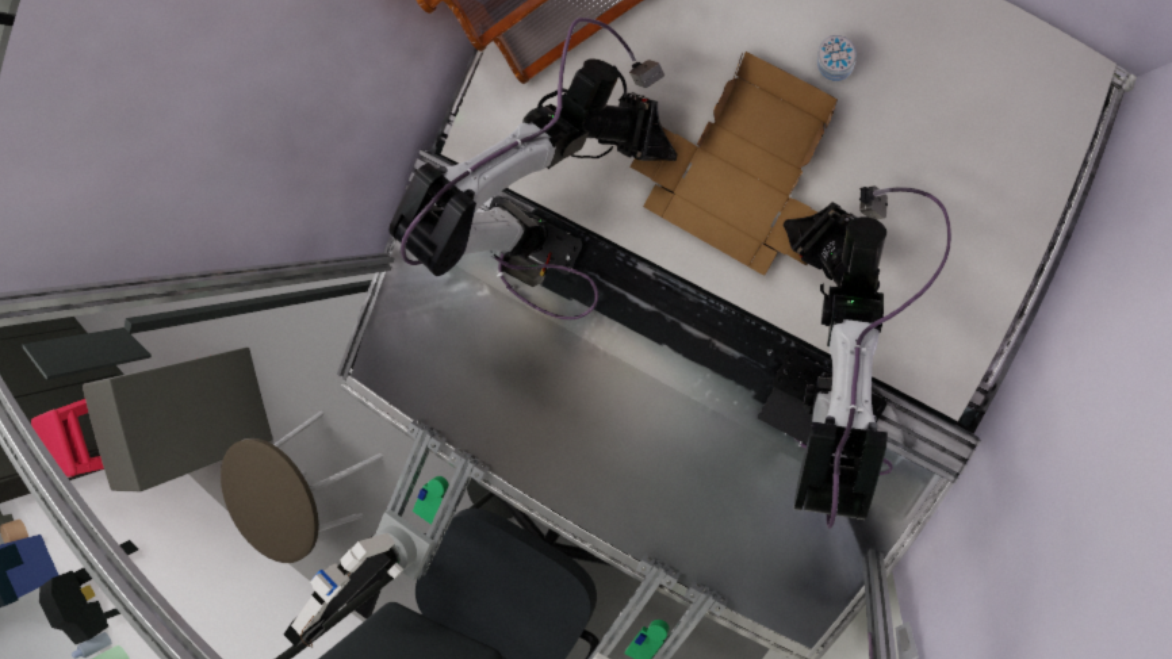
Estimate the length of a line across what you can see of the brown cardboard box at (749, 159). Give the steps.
Actual span ≈ 32.3 cm
Opposite edges: (703, 241), (797, 77)
Apparent span = √((797 − 703)² + (241 − 77)²) = 189 px
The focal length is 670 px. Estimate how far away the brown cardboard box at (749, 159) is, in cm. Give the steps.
Depth = focal length × actual span ÷ apparent span = 670 × 32.3 ÷ 189 = 114.5 cm
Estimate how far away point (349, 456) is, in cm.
236.9
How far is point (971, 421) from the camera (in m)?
1.029
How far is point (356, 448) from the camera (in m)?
2.355
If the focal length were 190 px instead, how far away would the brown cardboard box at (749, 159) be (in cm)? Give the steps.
Depth = focal length × actual span ÷ apparent span = 190 × 32.3 ÷ 189 = 32.5 cm
